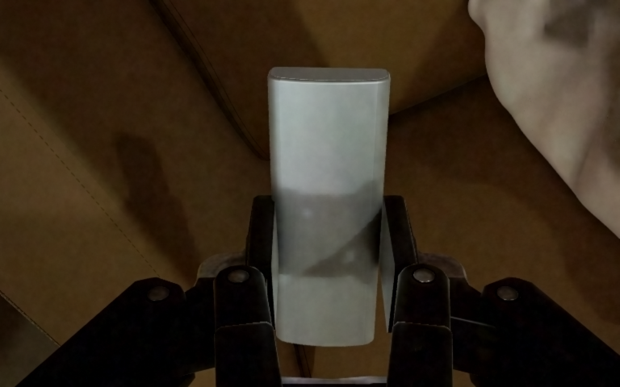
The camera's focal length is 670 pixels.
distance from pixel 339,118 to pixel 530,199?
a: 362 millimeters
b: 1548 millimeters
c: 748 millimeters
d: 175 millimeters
a
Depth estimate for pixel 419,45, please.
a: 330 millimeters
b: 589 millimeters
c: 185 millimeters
b
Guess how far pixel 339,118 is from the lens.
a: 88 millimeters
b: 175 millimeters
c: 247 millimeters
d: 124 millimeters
b
